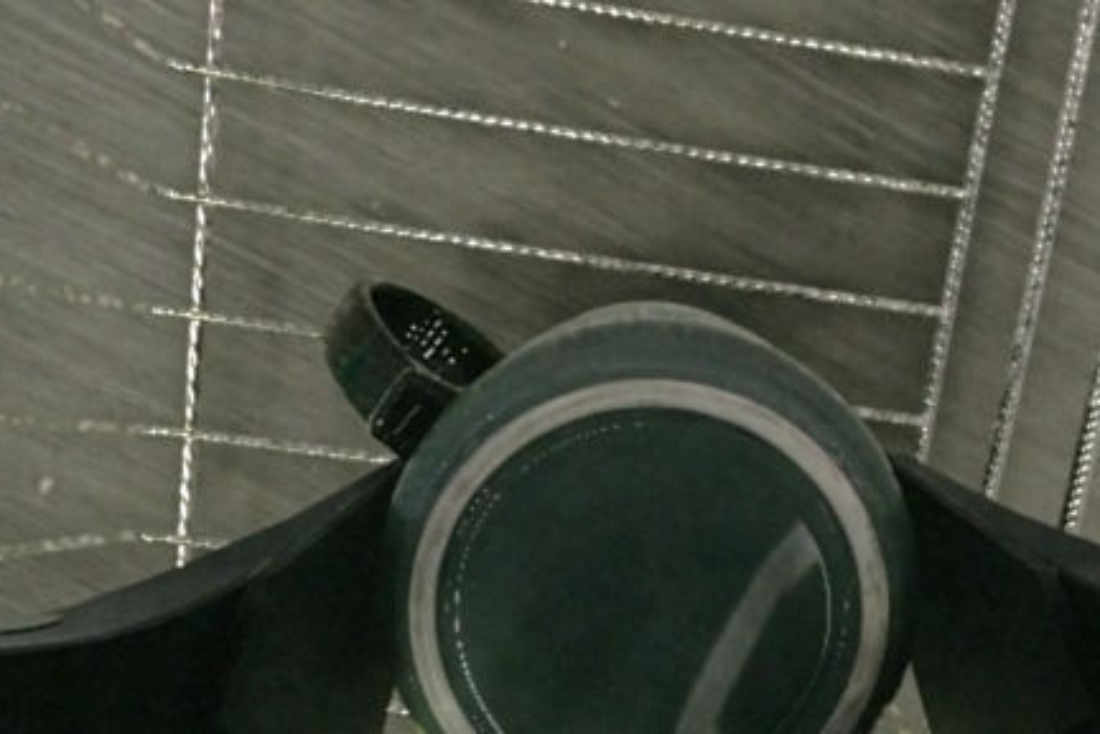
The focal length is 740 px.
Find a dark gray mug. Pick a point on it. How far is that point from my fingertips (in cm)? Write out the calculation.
Where the fingertips would meet: pixel (647, 446), depth ≈ 14.3 cm
Dark gray mug: pixel (556, 579), depth ≈ 11.0 cm
Forward = object depth - fingertip depth = 11.0 - 14.3 = -3.3 cm
Right of the fingertips ≈ -1.3 cm
Down from the fingertips ≈ 1.7 cm
Distance = √(forward² + right² + down²) = √((-3.3)² + (-1.3)² + 1.7²) = 3.9 cm
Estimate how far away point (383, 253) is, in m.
0.22
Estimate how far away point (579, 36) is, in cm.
21.1
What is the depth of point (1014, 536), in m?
0.10
